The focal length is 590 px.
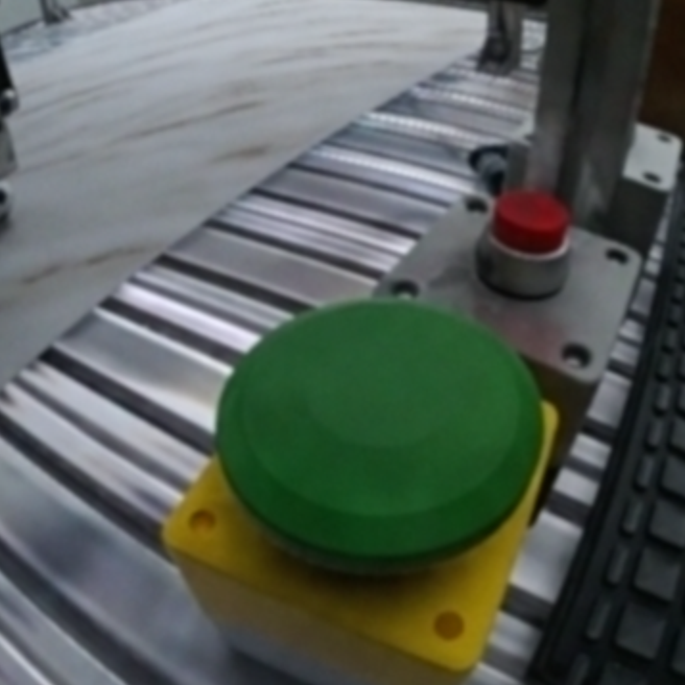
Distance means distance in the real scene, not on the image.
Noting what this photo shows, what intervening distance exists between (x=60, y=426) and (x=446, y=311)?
0.169 metres

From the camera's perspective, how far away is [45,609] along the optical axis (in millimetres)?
171

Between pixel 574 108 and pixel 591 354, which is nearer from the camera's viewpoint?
pixel 591 354

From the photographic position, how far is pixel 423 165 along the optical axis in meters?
0.374

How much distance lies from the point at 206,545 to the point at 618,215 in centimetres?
20.0

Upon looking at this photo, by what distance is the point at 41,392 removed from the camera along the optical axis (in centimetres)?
23.2

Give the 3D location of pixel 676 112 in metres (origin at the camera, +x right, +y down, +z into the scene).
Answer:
(0.259, -0.188, 0.391)

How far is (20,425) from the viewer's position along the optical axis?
0.717 ft

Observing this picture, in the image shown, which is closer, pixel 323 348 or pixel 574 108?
pixel 323 348

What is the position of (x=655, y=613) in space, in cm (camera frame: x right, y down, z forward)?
(8.9, 7.2, 13.7)

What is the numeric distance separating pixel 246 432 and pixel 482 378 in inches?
1.71

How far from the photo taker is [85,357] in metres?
0.246

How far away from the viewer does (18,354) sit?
0.817ft

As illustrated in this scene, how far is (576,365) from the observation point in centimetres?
13.9

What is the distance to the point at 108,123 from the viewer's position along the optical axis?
462 mm

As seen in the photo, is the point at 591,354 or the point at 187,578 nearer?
the point at 187,578

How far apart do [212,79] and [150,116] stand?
0.096 meters
